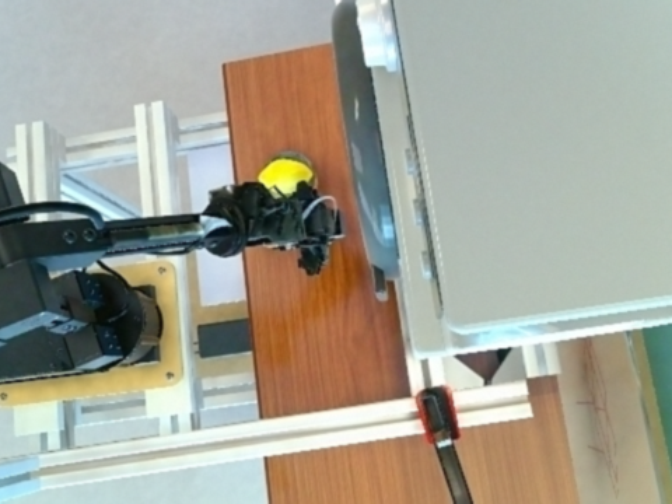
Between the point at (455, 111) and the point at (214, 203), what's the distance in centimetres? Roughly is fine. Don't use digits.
twenty-seven centimetres

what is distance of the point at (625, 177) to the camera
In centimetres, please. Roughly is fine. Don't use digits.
thirty-three centimetres

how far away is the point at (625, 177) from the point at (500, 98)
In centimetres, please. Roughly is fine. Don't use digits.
seven centimetres

